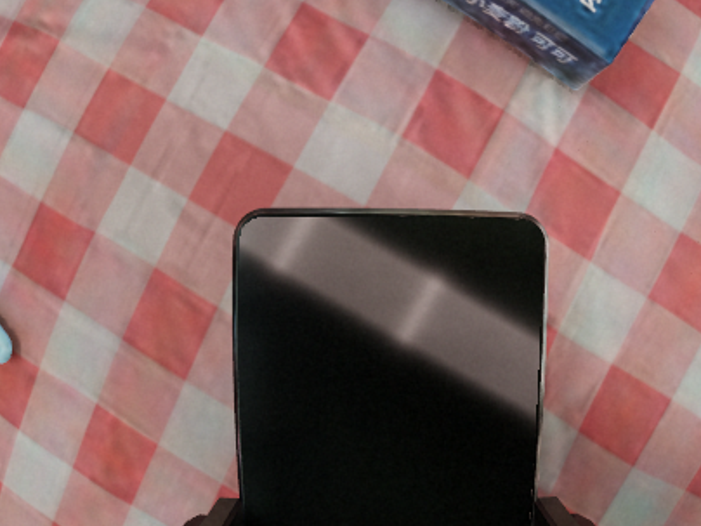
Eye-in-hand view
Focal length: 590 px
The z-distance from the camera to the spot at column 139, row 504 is 219 millimeters.
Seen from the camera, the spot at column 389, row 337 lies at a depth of 131 millimeters.
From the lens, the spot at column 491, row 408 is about 129 millimeters away.
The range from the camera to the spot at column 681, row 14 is 208 millimeters.
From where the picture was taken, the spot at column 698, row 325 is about 206 millimeters away.
